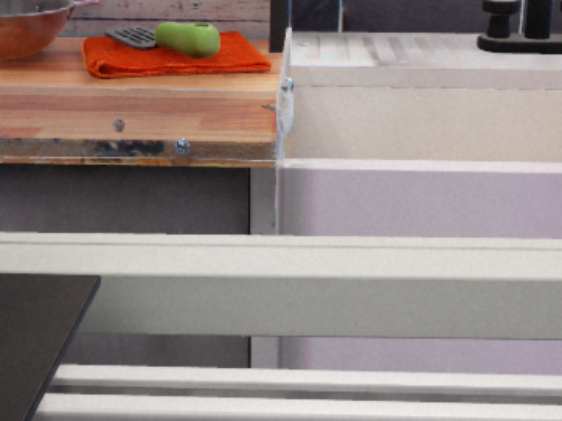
<question>From this vantage point, how far off is the spatula at (174, 36)?
a) 52.8 centimeters
b) 85.8 centimeters</question>
<answer>a</answer>
<question>Of the orange cloth at (244, 56) and the spot at pixel (289, 208), which lies nearer to the camera?
a) the orange cloth at (244, 56)
b) the spot at pixel (289, 208)</question>
<answer>b</answer>
<question>How far is the spot at pixel (73, 163) from where the picture was taken?
a) 39.3 centimeters
b) 74.7 centimeters</question>
<answer>a</answer>
<question>the spot at pixel (477, 93) vs the spot at pixel (333, 179), which is further away
a) the spot at pixel (477, 93)
b) the spot at pixel (333, 179)</question>
<answer>a</answer>
<question>Figure out whether the spot at pixel (10, 222) or the spot at pixel (452, 52) is nearer the camera.
a) the spot at pixel (452, 52)
b) the spot at pixel (10, 222)</question>
<answer>b</answer>
